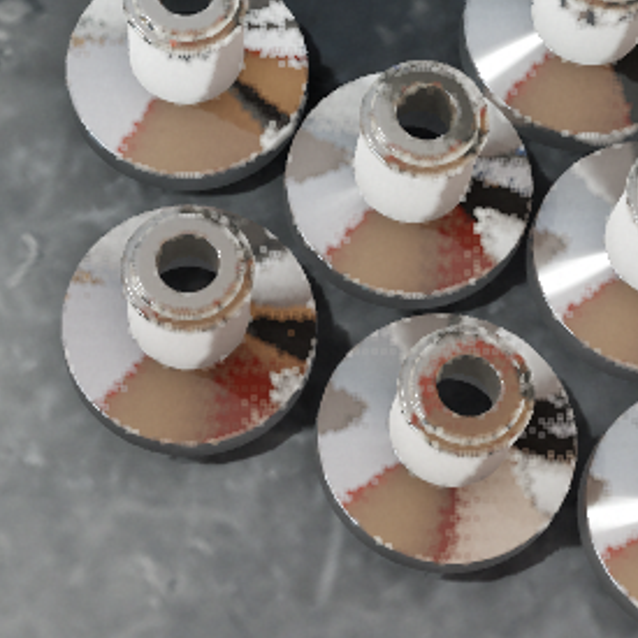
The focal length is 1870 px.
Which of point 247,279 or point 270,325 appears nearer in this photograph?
point 247,279

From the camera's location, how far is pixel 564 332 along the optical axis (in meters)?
0.415

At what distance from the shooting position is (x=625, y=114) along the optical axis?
1.409ft

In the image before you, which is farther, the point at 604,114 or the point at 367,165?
the point at 604,114

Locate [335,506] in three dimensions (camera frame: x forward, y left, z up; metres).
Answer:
(0.400, -0.003, -0.040)

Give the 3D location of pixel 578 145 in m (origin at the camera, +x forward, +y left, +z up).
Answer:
(0.433, -0.060, 0.040)

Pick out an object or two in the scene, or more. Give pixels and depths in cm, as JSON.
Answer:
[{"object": "chrome fitting", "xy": [131, 56], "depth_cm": 41.8}]

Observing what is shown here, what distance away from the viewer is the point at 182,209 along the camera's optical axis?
0.382 m

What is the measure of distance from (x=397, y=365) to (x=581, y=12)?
0.087 m

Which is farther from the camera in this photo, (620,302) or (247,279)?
(620,302)

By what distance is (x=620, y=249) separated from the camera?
40.3 centimetres

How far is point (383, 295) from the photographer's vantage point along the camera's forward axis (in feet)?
1.360

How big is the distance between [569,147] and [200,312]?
0.110 m

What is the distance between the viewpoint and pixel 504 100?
1.412ft

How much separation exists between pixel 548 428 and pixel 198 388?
7.5 centimetres

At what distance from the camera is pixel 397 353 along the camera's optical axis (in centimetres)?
40.5

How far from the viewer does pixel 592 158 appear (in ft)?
1.398

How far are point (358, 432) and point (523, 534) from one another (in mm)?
41
